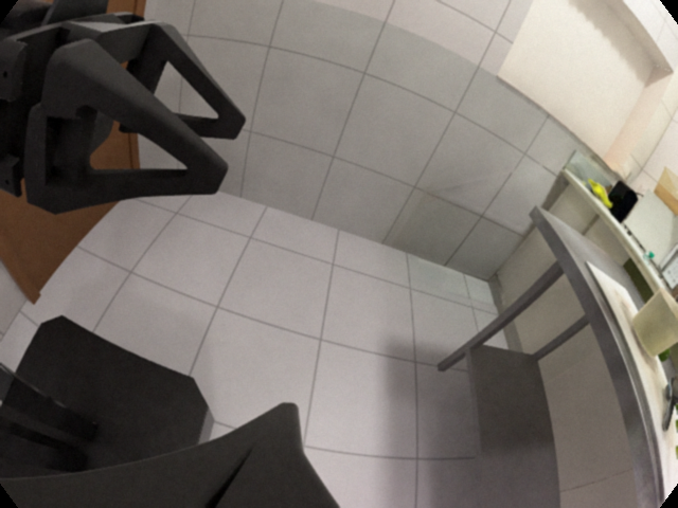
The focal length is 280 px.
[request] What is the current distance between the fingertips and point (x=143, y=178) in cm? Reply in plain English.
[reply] Right now, point (x=143, y=178) is 9.9 centimetres from the gripper tips.
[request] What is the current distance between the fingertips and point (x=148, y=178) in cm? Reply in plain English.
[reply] Right now, point (x=148, y=178) is 9.8 centimetres from the gripper tips.
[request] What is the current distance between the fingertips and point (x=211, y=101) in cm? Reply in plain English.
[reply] Right now, point (x=211, y=101) is 14.9 centimetres from the gripper tips.
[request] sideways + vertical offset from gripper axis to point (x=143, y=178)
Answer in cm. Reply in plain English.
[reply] The in-plane displacement from the gripper axis to point (x=143, y=178) amounts to 6.0 centimetres left and 7.5 centimetres up.
